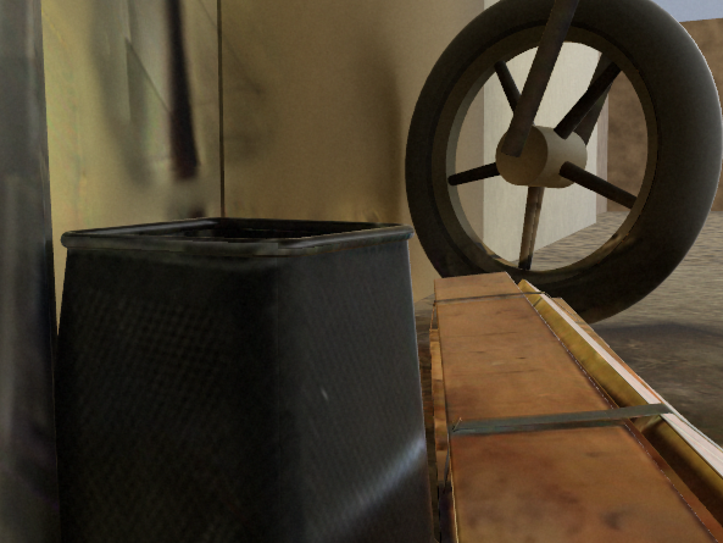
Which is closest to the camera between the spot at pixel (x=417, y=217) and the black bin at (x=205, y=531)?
The black bin at (x=205, y=531).

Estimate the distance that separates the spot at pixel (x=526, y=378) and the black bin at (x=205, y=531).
About 29.2 cm.

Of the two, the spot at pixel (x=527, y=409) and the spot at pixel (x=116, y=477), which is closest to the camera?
The spot at pixel (x=116, y=477).

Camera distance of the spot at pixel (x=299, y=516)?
About 39.8 cm.

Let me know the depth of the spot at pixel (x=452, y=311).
About 90.1 cm.

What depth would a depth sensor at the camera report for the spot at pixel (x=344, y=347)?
About 42.9 cm.

